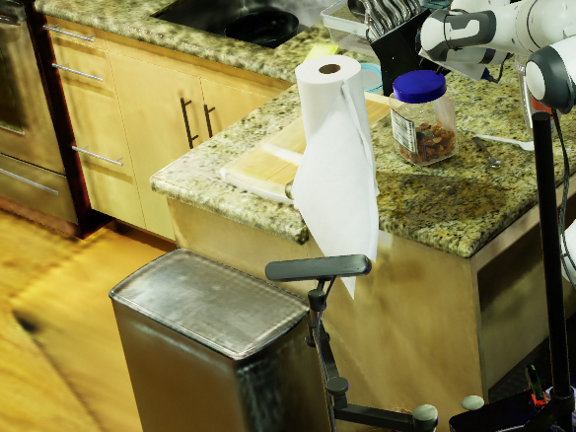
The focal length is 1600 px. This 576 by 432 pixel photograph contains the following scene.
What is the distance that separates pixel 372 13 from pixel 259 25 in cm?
91.1

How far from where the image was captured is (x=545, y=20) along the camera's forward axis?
2.773m

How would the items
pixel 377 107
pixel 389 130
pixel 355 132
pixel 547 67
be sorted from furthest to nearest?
pixel 377 107 → pixel 389 130 → pixel 355 132 → pixel 547 67

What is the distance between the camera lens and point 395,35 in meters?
3.864

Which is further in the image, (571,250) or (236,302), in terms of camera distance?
(236,302)

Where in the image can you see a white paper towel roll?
(341, 204)

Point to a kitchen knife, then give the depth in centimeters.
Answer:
(371, 10), 394.5 centimeters

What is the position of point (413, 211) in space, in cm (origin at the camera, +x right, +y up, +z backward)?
(26.2, 0.9, -333.0)

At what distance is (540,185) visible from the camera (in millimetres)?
2246

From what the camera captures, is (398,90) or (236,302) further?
(236,302)

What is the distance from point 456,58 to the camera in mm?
3088

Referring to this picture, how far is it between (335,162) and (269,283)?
1.801 ft

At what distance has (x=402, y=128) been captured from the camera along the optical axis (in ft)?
11.363

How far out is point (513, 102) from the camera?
3.674 meters

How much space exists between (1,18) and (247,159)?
4.588 feet

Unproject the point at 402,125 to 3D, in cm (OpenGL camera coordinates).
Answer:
(24.8, 19.5, -345.8)

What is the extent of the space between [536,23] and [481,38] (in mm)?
153

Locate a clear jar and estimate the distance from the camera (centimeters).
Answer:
(418, 126), 342.4 centimeters

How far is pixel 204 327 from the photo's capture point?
362.1 centimetres

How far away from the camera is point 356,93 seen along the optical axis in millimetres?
3290
